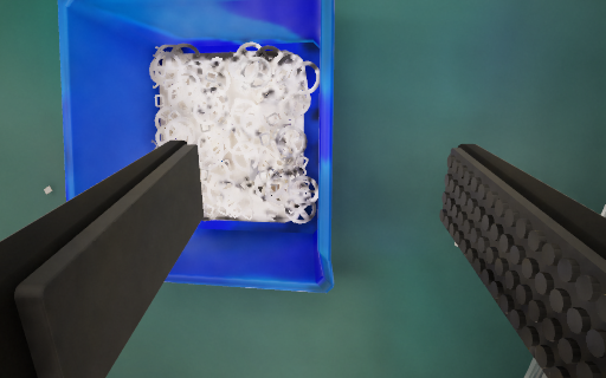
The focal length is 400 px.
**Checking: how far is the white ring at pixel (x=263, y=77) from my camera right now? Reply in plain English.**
The camera is separated from the white ring at pixel (x=263, y=77) by 21 cm.

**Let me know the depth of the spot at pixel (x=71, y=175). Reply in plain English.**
The distance between the lens and the spot at pixel (x=71, y=175) is 17 cm.

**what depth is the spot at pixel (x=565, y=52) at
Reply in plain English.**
The spot at pixel (x=565, y=52) appears at a camera distance of 19 cm.

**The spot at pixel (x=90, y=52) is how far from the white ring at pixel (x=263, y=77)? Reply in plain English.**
The straight-line distance between the white ring at pixel (x=263, y=77) and the spot at pixel (x=90, y=52) is 8 cm.

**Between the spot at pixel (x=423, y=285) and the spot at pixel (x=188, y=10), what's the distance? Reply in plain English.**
Straight-line distance, the spot at pixel (x=423, y=285) to the spot at pixel (x=188, y=10): 18 cm.

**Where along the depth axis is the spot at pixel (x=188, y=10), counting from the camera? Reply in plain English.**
From where the picture was taken, the spot at pixel (x=188, y=10) is about 18 cm away.

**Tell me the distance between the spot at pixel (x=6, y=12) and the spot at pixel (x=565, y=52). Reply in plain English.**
Measured point to point, the spot at pixel (x=6, y=12) and the spot at pixel (x=565, y=52) are 31 cm apart.

